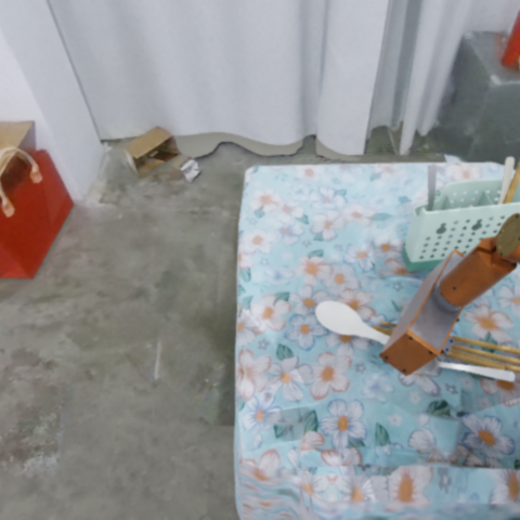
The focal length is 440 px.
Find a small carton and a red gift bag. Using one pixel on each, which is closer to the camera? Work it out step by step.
Small carton: at (164, 145), depth ≈ 176.4 cm
Red gift bag: at (34, 190), depth ≈ 143.6 cm
Compare the depths: 143.6 < 176.4
Closer: red gift bag
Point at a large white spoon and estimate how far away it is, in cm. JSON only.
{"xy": [349, 323], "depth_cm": 71.2}
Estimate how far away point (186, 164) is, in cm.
174.2
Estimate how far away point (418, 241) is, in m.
0.725
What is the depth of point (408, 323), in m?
0.523
